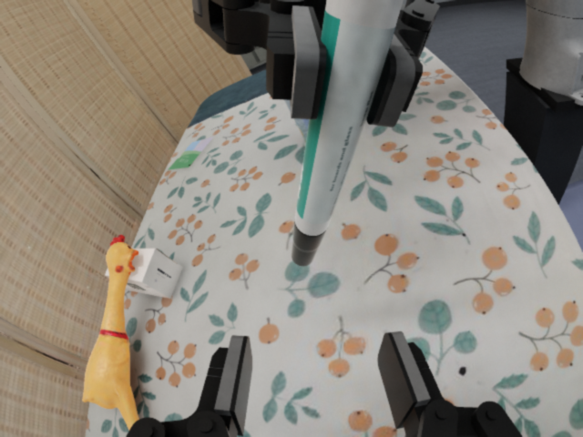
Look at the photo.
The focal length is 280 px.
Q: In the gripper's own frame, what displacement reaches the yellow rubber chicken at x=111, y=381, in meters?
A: Left: 0.248m, then down: 0.208m, then forward: 0.086m.
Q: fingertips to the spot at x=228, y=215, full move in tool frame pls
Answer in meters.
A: Left: 0.114m, then down: 0.072m, then forward: 0.334m.
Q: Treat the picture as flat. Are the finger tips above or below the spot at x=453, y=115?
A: Below.
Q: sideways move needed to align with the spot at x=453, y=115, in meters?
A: Right: 0.248m.
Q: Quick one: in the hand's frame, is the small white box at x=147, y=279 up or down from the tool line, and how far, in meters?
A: Down: 0.120m.
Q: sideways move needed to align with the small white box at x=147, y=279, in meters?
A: Left: 0.215m.
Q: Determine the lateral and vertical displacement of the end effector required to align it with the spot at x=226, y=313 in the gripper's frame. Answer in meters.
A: Left: 0.093m, then down: 0.144m.
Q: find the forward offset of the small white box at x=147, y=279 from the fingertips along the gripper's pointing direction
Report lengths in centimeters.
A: Around 21.0cm.
